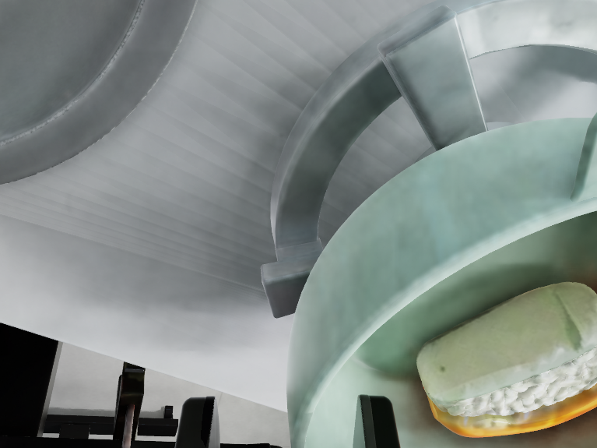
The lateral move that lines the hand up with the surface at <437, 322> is 4.5 centimeters right.
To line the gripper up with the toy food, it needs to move 6.1 centimeters right.
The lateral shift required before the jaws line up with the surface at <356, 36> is 1.8 centimeters right.
